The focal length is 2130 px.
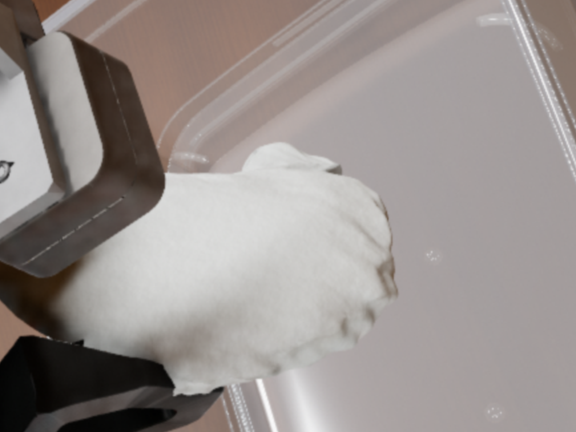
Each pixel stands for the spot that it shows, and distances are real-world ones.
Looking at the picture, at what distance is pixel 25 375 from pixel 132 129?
0.067 meters

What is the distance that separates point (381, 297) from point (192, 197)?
0.200 ft

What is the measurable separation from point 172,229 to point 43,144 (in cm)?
11.1

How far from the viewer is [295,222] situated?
0.566 m

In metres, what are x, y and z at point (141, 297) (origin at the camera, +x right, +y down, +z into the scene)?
(-0.038, 0.021, 0.558)

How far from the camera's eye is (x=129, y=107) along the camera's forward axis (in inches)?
19.05

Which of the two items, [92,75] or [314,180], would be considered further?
[314,180]

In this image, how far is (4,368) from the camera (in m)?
0.512

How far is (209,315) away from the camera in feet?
1.809

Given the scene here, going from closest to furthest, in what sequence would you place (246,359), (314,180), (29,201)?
(29,201) < (246,359) < (314,180)

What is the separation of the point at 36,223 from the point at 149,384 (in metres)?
0.081

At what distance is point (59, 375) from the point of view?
50.7 cm

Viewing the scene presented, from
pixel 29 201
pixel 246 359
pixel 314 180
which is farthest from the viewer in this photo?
pixel 314 180

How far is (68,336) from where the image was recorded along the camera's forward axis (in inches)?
21.97

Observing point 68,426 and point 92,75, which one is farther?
point 68,426

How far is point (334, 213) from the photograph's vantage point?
0.569 m

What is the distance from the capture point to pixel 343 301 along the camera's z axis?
552mm

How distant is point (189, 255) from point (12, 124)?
105mm

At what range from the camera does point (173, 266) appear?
0.564 meters

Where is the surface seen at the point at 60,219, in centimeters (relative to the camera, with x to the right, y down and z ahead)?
(-5.0, 0.1, 47.2)

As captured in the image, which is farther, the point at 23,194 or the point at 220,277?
the point at 220,277

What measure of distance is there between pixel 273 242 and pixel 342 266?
0.066 feet

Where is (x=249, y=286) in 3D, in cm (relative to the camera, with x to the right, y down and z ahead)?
(-1.0, 1.8, 55.5)
